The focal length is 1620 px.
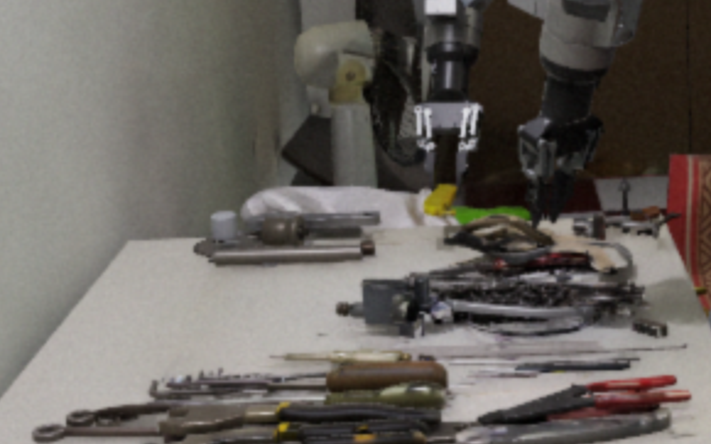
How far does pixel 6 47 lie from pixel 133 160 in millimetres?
594

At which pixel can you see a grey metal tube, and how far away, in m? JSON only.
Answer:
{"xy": [346, 251], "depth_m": 2.027}

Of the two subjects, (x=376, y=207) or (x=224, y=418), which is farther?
(x=376, y=207)

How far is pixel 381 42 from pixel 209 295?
1107mm

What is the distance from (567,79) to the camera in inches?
61.58

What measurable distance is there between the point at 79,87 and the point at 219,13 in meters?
1.095

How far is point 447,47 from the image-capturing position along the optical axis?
2.117 meters

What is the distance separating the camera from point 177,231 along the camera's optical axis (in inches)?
103.99

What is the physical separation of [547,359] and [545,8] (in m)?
0.351

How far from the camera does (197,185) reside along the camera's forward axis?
2828 millimetres

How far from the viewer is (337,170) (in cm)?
296.1

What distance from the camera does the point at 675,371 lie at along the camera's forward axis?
5.149 ft

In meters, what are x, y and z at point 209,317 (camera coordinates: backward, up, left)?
(-1.855, -0.108, 0.165)

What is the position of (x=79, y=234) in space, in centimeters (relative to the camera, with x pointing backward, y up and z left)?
(-203.7, -1.5, 34.1)

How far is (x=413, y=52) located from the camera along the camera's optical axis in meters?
2.954

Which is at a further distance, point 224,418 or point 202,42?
point 202,42

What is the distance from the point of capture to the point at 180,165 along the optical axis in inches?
105.73
